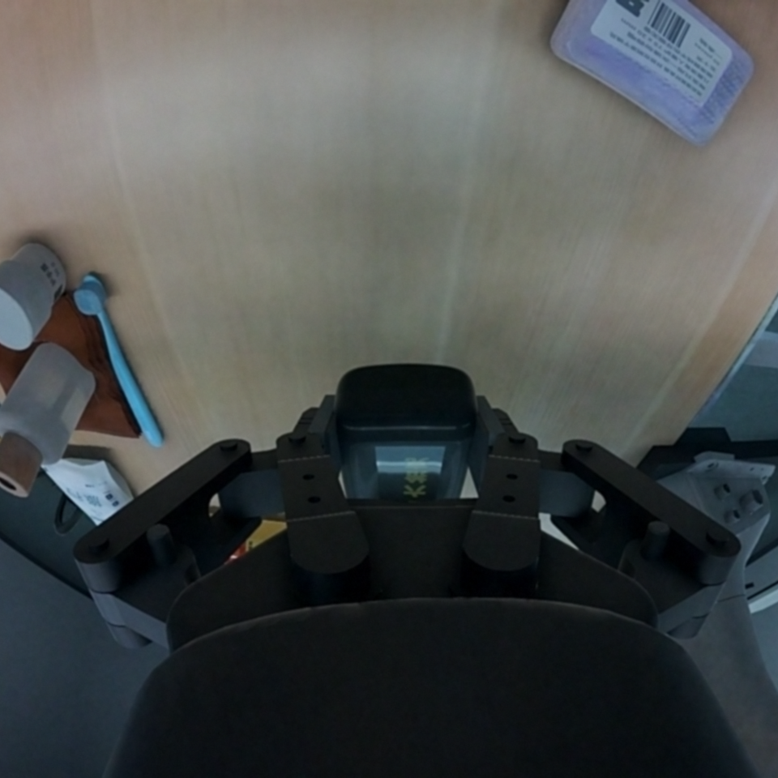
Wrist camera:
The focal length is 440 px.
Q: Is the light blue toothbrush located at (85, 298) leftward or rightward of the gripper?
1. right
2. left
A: 2
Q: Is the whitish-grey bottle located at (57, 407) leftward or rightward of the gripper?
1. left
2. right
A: 1
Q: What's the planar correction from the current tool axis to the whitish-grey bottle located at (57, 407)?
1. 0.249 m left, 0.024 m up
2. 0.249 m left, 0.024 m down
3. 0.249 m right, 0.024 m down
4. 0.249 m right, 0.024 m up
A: 2
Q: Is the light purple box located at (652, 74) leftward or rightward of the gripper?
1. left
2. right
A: 2
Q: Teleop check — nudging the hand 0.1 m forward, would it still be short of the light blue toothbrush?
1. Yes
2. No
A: 2
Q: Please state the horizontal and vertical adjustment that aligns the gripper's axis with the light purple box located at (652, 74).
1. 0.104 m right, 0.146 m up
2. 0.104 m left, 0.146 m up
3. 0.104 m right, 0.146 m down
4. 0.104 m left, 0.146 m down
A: 1
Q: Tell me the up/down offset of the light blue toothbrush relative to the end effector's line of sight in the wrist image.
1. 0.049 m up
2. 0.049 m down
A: 1
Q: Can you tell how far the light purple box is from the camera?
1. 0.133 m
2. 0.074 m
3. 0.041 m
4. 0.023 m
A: 1
